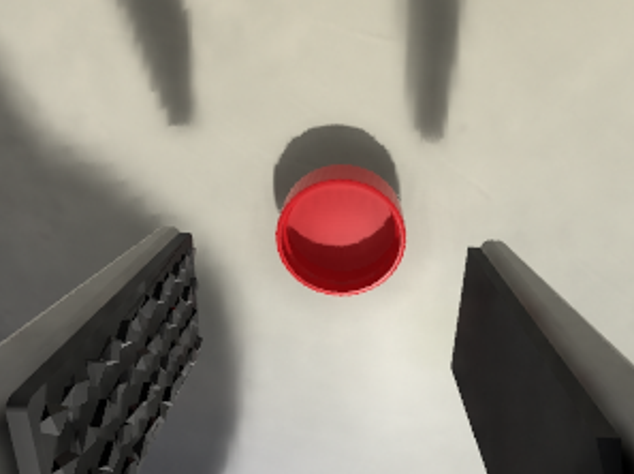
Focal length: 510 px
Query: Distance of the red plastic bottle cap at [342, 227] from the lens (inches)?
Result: 5.0 inches.
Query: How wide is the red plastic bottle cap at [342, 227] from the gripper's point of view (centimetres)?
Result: 3.0 centimetres.
